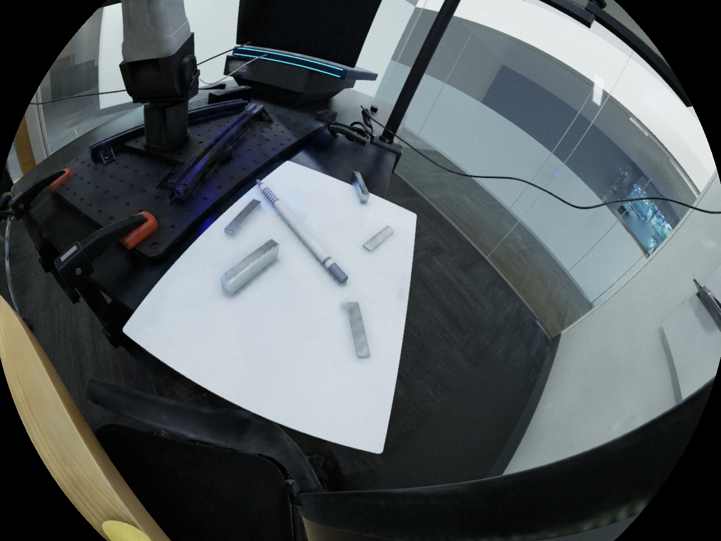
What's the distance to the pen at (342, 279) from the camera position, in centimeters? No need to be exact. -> 22 centimeters.
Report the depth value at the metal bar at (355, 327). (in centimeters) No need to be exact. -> 20 centimeters.
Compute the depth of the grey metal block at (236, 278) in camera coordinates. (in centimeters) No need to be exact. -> 17 centimeters.
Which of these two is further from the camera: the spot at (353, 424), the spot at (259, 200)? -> The spot at (259, 200).
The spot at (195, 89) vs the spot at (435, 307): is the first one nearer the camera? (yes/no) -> Yes.
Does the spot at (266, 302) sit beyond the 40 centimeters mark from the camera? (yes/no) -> No.
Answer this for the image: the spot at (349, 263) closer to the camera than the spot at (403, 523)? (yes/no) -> No.
